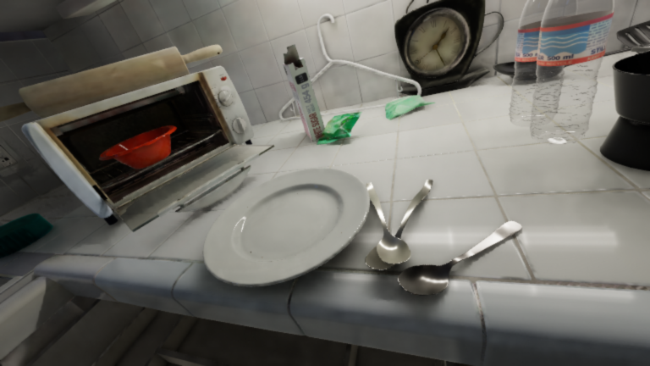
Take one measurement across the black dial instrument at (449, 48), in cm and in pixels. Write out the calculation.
Real span ≈ 19.6 cm
Opposite edges: (397, 48), (487, 48)
Apparent span = 487 - 397 = 90 px
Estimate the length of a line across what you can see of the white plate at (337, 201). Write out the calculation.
Real span ≈ 20.3 cm
Opposite edges: (206, 267), (366, 187)
Apparent span = √((366 - 206)² + (267 - 187)²) = 179 px
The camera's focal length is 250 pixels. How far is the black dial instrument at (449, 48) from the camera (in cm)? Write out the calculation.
Distance from the camera = focal length · real span / apparent span = 250 · 19.6 / 90 = 54.4 cm
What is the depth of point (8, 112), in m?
0.44
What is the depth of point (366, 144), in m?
0.47
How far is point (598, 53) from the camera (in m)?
0.26
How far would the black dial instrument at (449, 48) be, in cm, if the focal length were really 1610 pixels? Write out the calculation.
Distance from the camera = focal length · real span / apparent span = 1610 · 19.6 / 90 = 350.6 cm
